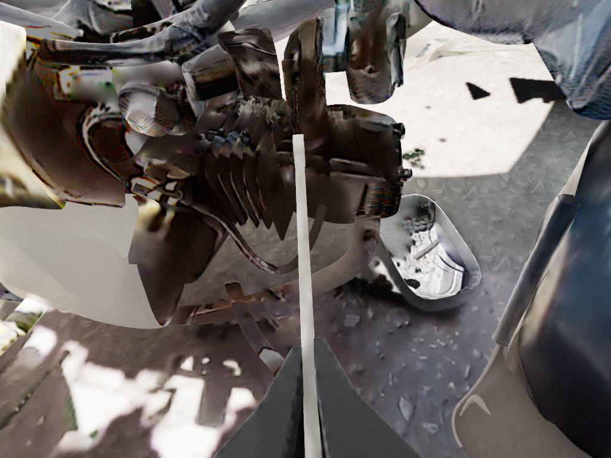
Between the tray seen at column 428, row 243 and the long off-white bar seen at column 302, row 219, the object deeper in the scene is the tray.
Of the spot at pixel column 110, row 23 and the spot at pixel column 357, row 238, the one sitting further away is the spot at pixel column 357, row 238.
From the camera's viewpoint, the farther of the spot at pixel column 141, row 113 and the spot at pixel column 289, row 169 is the spot at pixel column 289, row 169.
Of the spot at pixel column 232, row 121 and the spot at pixel column 299, row 380, the one in front from the camera's view is the spot at pixel column 299, row 380.
The spot at pixel column 354, row 192 has a depth from the camera of 272 mm.
